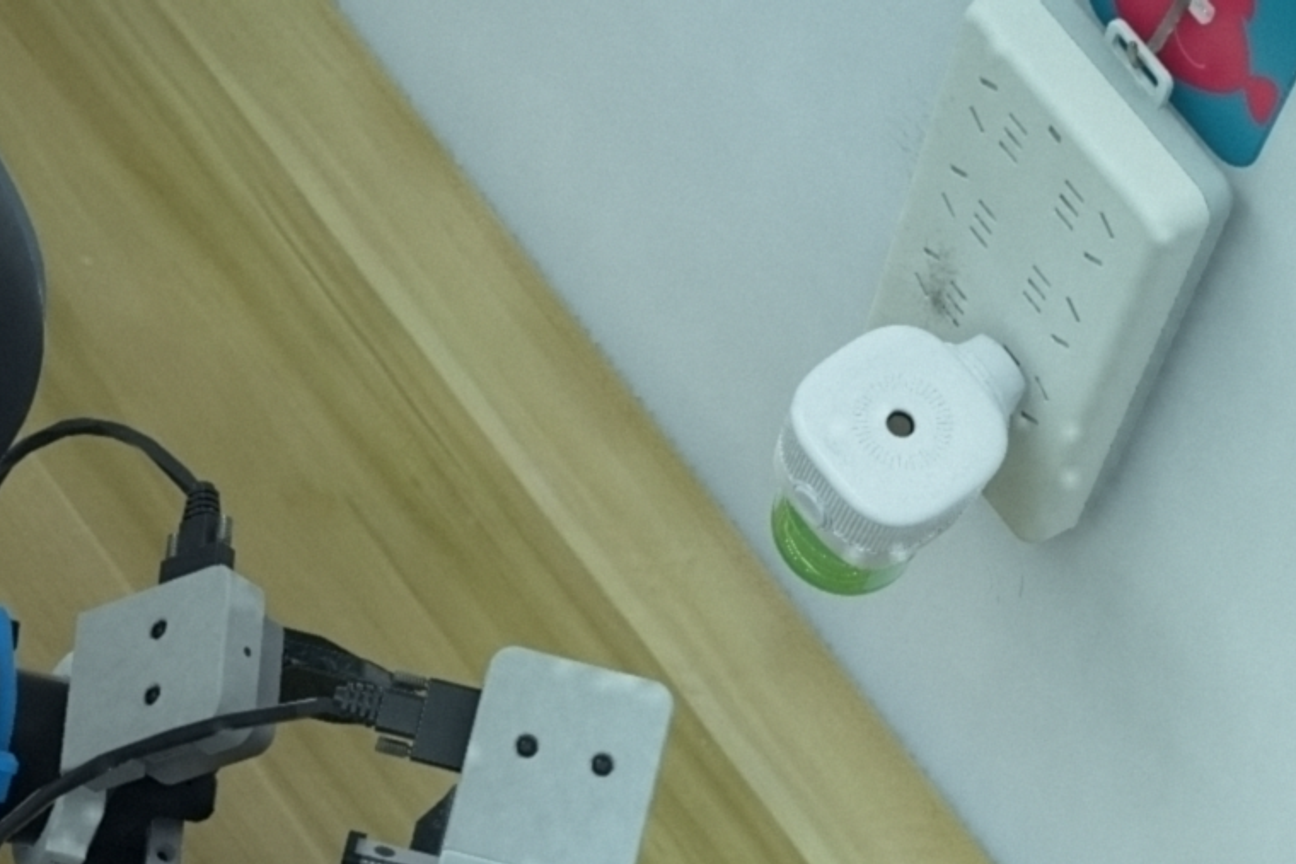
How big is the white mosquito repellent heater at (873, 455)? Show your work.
Physical size ≈ 7.5 cm
Edges: (806, 523), (991, 339)
Size in pixels = √((991 − 806)² + (523 − 339)²) = 261 px
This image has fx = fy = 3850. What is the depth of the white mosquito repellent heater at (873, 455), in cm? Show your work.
Distance from the camera = focal length × physical size / size in pixels = 3850 × 7.5 / 261 = 110.6 cm
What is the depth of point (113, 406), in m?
1.333
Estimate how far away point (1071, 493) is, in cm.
113.1
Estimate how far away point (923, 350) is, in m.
1.082
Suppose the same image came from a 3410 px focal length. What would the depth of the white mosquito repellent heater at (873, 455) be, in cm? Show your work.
Distance from the camera = focal length × physical size / size in pixels = 3410 × 7.5 / 261 = 98.0 cm
